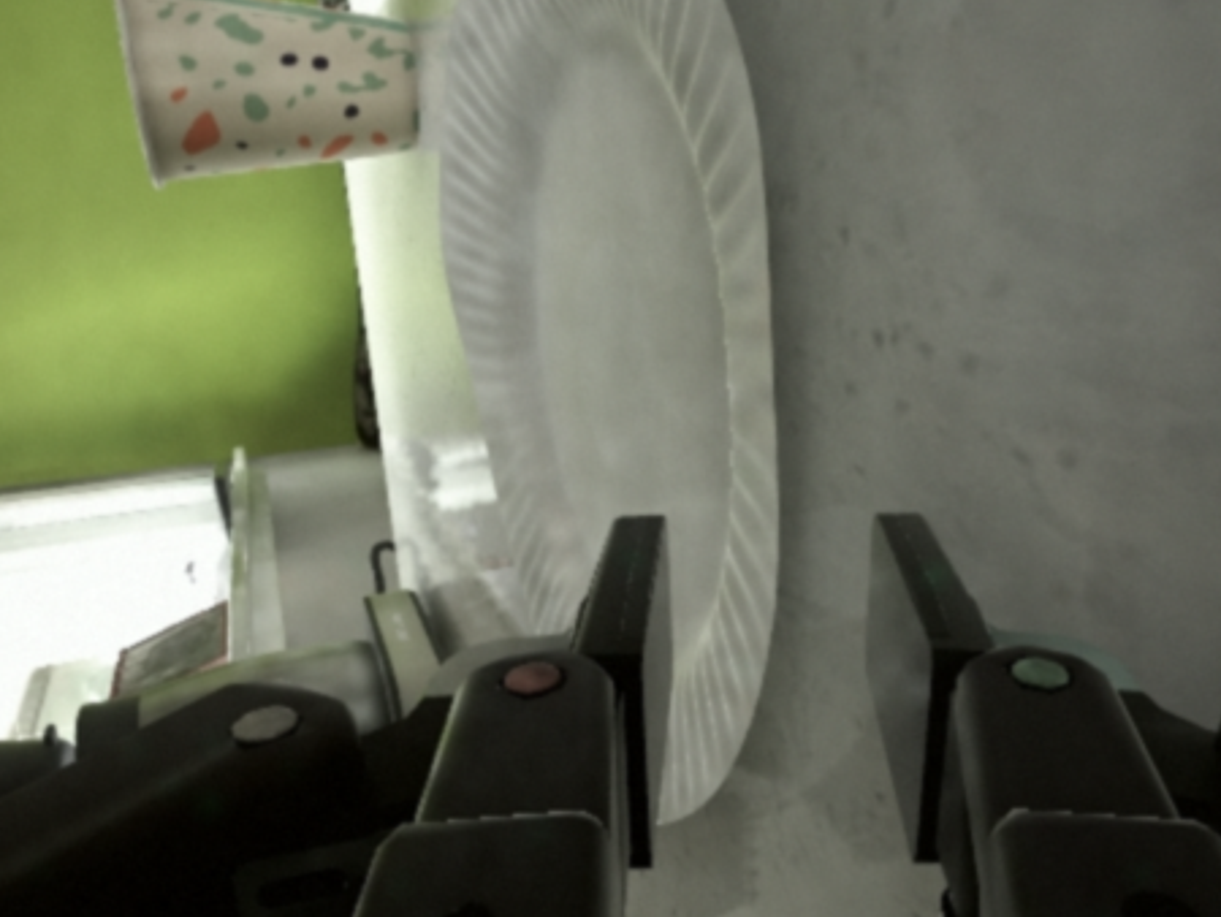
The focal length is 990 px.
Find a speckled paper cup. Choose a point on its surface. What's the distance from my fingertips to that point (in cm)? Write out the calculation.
Where the fingertips would meet: at (770, 589), depth ≈ 12.0 cm
Speckled paper cup: at (332, 74), depth ≈ 42.5 cm
Ahead = object depth - fingertip depth = 42.5 - 12.0 = 30.5 cm
Right of the fingertips ≈ -17.8 cm
Down from the fingertips ≈ -19.0 cm
Total distance = √(ahead² + right² + down²) = √(30.5² + (-17.8)² + (-19.0)²) = 40.1 cm
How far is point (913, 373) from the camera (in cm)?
13.8
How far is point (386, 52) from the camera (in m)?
0.436
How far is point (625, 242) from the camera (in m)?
0.231
